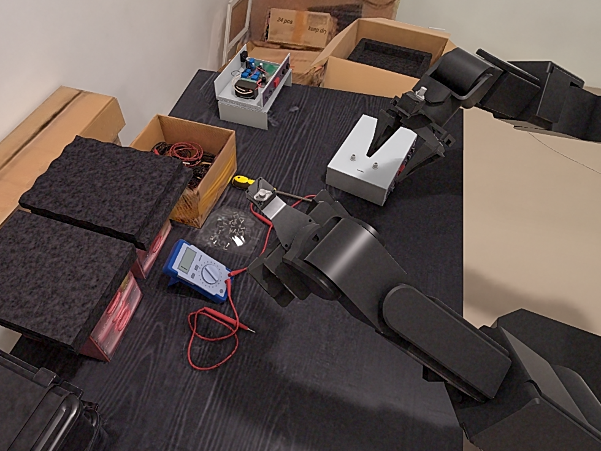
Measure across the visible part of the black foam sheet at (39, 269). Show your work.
Real size ≈ 19.6 cm
Edges: (17, 328), (59, 221)
Size in pixels = √((59 − 17)² + (328 − 221)²) = 115 px
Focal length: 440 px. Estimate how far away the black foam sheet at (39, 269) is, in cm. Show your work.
Distance = focal length × real size ÷ size in pixels = 440 × 19.6 ÷ 115 = 75.0 cm
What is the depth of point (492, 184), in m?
2.014
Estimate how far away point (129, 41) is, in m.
1.704
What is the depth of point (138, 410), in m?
0.741
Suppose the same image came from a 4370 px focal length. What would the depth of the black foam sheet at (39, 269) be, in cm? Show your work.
Distance = focal length × real size ÷ size in pixels = 4370 × 19.6 ÷ 115 = 744.8 cm
